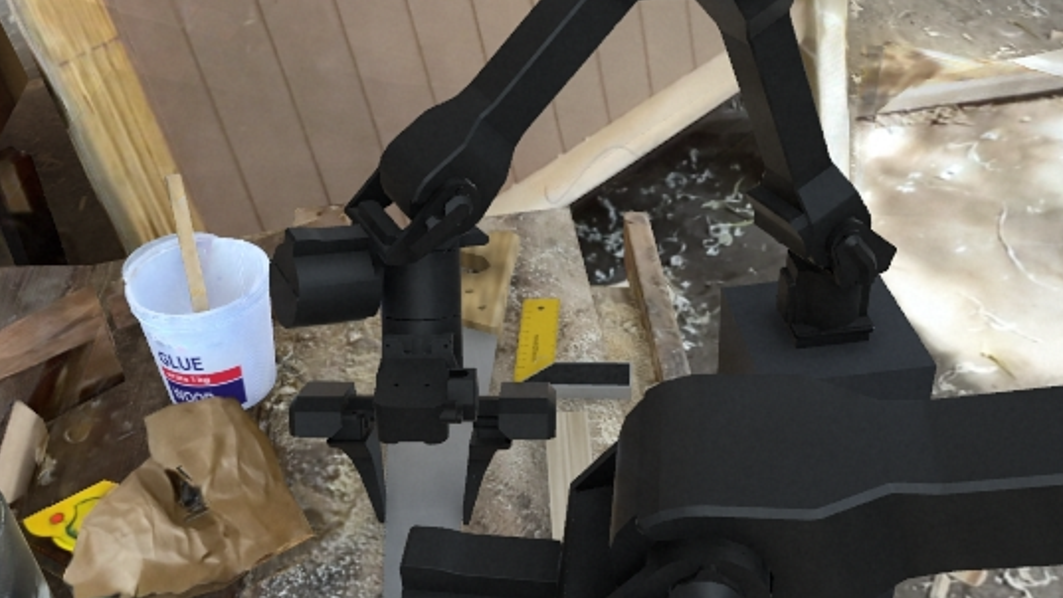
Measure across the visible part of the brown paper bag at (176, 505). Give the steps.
Physical span ≈ 17.7 cm
Edges: (69, 559), (276, 456)
Span in the image = √((276 − 69)² + (559 − 456)²) = 231 px
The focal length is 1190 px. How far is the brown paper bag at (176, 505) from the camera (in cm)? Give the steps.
Distance from the camera = focal length × physical span / span in the image = 1190 × 17.7 / 231 = 91.2 cm
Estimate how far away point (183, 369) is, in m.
1.001
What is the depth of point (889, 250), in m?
0.951
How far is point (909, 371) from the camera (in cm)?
97.5
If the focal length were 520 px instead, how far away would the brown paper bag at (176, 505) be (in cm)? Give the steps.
Distance from the camera = focal length × physical span / span in the image = 520 × 17.7 / 231 = 39.8 cm
